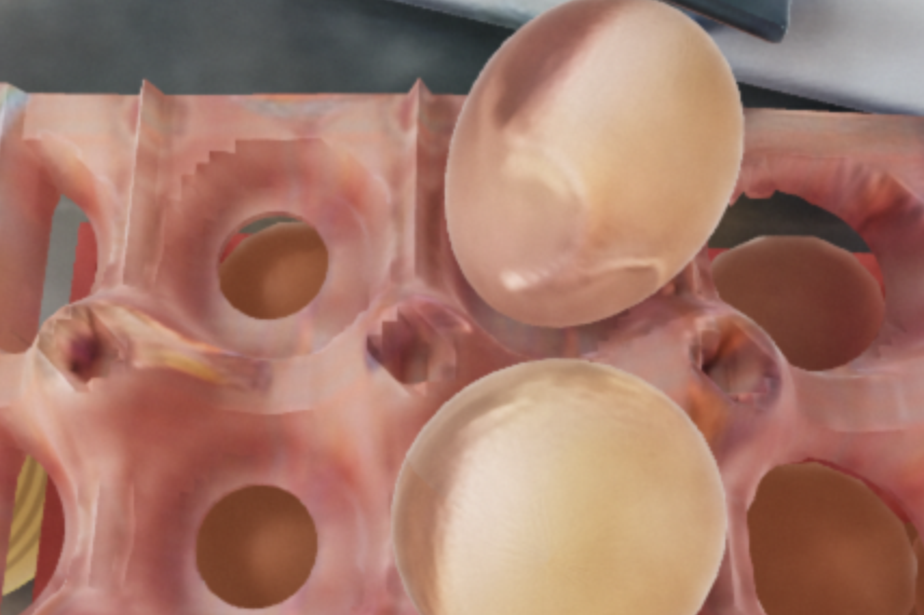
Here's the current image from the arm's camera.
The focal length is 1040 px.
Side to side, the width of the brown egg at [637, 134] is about 39 millimetres.
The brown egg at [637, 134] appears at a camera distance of 134 millimetres.
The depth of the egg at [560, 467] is 117 millimetres.
